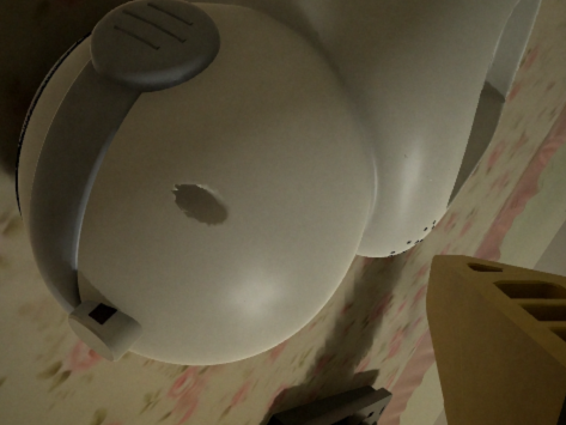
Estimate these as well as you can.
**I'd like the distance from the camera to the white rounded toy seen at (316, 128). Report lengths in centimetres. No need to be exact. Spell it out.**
Sixteen centimetres

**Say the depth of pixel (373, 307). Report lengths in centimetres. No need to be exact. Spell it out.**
Fifty-seven centimetres

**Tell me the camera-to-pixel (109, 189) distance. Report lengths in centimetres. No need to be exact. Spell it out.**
Fifteen centimetres

